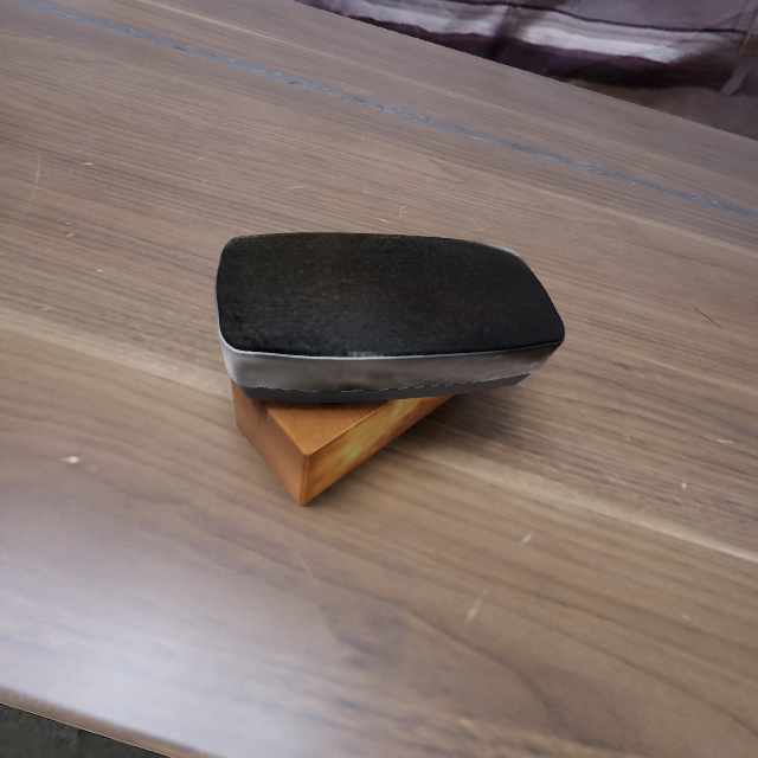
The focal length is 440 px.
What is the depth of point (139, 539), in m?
0.144
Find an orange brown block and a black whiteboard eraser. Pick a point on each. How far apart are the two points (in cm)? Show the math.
Orange brown block: at (319, 429), depth ≈ 13.6 cm
Black whiteboard eraser: at (466, 327), depth ≈ 13.7 cm
Offset across the image ≈ 5.6 cm
Depth offset = 13.7 - 13.6 = 0.1 cm
Straight-line distance = sqrt(offset across the image^2 + depth offset^2) = sqrt(5.6^2 + 0.1^2) = 5.6 cm
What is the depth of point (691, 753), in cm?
13.5
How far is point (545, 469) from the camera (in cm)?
19.1
